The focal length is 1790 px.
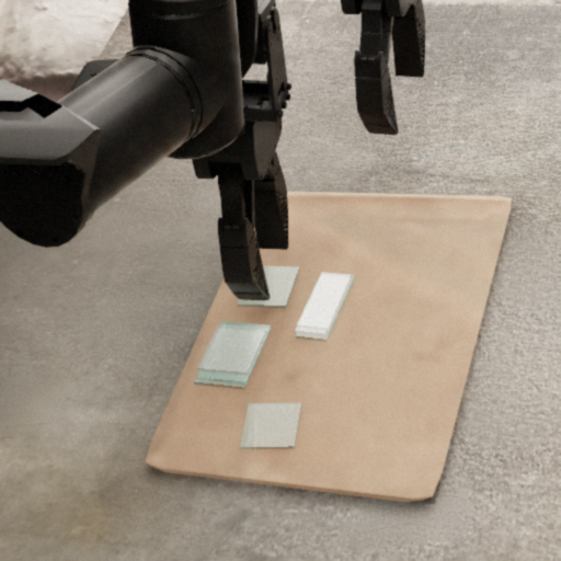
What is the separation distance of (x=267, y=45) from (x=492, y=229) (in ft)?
1.10

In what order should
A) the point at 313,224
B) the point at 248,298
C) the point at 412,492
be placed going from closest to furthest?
the point at 412,492 < the point at 248,298 < the point at 313,224

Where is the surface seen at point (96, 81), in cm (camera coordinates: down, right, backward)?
(-13.6, -12.6, -122.7)

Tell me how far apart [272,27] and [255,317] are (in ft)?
0.95

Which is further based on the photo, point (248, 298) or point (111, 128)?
point (248, 298)

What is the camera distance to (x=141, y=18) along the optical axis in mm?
1263

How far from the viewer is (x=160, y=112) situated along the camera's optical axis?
1229 mm

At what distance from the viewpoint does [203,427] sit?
1.45 meters

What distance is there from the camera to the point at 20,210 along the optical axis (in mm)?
1187

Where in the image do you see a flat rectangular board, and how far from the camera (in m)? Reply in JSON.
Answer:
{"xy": [393, 379], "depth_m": 1.466}

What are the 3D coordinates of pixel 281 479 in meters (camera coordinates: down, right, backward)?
(0.155, 0.000, -1.397)

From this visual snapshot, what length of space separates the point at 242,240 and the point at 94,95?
0.29m

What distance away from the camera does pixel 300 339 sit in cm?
152.2

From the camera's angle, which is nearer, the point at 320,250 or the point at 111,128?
the point at 111,128

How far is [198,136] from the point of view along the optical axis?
129.9cm

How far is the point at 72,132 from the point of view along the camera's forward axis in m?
1.11

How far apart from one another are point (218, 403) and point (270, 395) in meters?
0.04

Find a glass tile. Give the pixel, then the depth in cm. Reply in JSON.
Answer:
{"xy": [275, 423], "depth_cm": 144.2}

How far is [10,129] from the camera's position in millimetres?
1097
